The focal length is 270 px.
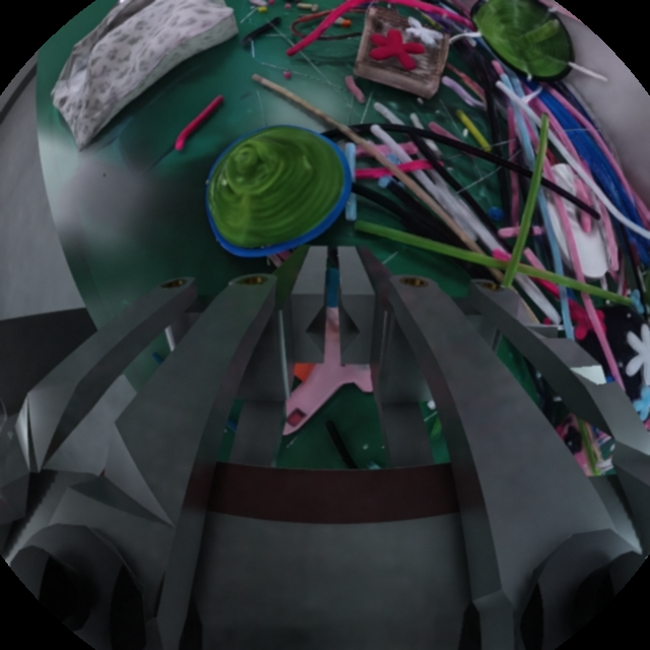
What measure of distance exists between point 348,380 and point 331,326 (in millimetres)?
42

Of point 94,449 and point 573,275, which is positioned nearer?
point 573,275

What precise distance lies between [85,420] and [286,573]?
5.827 feet

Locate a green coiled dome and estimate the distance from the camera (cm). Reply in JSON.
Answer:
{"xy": [247, 180], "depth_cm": 15.4}

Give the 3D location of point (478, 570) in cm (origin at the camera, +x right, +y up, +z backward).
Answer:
(1.0, -1.5, -1.0)

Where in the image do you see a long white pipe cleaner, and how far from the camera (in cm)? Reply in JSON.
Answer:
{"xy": [605, 201], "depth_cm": 13.9}

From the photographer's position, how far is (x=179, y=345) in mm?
30

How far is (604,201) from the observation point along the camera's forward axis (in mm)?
140

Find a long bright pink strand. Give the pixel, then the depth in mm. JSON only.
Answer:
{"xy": [299, 46], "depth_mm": 158}

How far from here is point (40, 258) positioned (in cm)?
93.0

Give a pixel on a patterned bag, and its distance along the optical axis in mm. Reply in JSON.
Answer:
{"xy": [138, 81], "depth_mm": 153}

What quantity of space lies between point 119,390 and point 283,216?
4.353ft

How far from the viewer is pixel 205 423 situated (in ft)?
0.064

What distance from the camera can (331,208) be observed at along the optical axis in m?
0.176

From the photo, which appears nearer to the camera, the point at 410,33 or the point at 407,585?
the point at 407,585

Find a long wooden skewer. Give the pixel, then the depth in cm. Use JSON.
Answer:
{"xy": [415, 188], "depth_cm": 18.1}

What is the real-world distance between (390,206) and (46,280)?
1.786 m

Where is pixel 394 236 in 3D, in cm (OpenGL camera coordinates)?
(5.0, 6.4, -18.7)

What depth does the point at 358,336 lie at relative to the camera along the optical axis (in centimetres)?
6.7

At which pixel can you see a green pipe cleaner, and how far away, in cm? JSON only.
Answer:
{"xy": [381, 233], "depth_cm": 19.0}

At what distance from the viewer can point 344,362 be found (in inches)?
2.76

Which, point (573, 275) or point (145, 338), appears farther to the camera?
point (573, 275)

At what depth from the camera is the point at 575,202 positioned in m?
0.152
